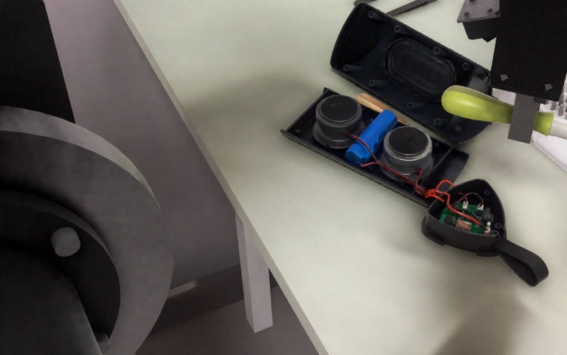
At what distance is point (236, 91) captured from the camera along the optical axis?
100.6 centimetres

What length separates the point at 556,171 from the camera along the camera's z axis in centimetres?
91.6

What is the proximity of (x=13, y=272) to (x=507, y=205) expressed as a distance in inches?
24.00

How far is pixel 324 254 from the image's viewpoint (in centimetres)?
85.9

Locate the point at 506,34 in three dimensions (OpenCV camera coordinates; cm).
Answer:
(13.0, -8.3, 57.5)

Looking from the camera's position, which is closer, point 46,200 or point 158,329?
point 46,200

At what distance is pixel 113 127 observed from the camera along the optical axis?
1.358 m

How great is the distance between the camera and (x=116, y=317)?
16.95 inches

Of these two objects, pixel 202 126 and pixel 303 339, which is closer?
pixel 202 126

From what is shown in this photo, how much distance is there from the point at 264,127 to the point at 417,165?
16.5 cm

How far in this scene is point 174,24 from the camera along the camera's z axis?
1.084 m

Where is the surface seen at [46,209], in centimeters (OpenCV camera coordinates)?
(-8.9, 1.2, 37.1)

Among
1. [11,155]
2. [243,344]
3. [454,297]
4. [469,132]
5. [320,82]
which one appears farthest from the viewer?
[243,344]

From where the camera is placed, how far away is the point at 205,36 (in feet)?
3.503

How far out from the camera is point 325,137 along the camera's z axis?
3.066 ft

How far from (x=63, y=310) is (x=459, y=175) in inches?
23.86

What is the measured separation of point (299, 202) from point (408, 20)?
286mm

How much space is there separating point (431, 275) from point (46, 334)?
21.19 inches

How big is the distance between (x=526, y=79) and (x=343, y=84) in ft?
1.394

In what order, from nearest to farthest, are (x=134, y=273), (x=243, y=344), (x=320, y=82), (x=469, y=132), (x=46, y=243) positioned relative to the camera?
(x=46, y=243) < (x=134, y=273) < (x=469, y=132) < (x=320, y=82) < (x=243, y=344)

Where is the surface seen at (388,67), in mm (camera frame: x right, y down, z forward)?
(107, -111, 1004)

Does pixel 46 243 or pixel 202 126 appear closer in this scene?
pixel 46 243

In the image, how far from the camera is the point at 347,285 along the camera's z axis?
83.6 cm
